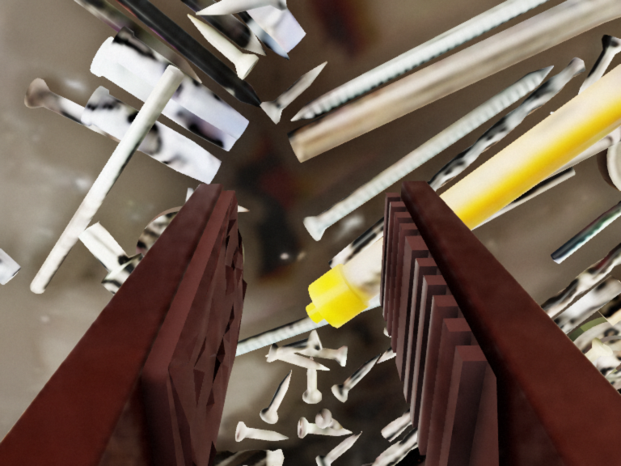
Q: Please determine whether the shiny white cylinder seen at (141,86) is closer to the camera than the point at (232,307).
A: No.
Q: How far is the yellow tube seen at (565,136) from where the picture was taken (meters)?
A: 0.116 m.
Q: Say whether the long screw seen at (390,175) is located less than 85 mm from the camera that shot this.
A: No.
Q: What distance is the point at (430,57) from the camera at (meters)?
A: 0.120 m.
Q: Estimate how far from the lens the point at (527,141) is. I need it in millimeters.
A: 120 mm.
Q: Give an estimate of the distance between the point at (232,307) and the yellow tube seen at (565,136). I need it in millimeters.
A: 93 mm.
